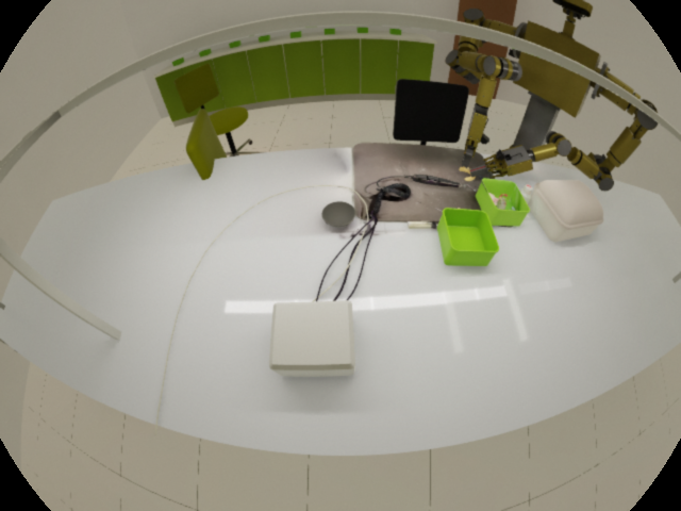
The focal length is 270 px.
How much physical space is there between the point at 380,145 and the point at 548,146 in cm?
60.5

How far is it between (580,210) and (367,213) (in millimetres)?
669

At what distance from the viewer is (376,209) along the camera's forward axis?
0.711m

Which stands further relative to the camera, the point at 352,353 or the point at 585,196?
the point at 585,196

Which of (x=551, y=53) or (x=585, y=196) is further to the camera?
(x=585, y=196)

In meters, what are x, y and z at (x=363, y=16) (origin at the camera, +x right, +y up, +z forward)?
(0.033, 0.346, 0.275)

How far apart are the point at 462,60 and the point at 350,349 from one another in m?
0.914

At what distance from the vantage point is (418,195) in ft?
2.498

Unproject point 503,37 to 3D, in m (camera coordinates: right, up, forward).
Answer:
(0.268, 0.357, 0.273)

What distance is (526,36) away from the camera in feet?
1.918

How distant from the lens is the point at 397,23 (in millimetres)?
283

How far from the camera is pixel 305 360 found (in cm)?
42.3

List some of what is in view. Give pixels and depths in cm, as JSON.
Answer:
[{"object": "black dental handpiece", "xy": [434, 181], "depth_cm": 76.8}, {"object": "grey bowl", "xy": [338, 209], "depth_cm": 72.7}, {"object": "beige container", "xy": [542, 209], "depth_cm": 66.6}, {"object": "green basket", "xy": [479, 241], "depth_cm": 65.6}]

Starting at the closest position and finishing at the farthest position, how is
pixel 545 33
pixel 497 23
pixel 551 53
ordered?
pixel 551 53 < pixel 545 33 < pixel 497 23

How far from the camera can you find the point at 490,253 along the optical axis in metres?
0.567

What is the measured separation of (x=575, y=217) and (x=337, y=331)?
2.461ft

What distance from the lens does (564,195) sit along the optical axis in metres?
0.591

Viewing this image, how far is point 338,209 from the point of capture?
727mm
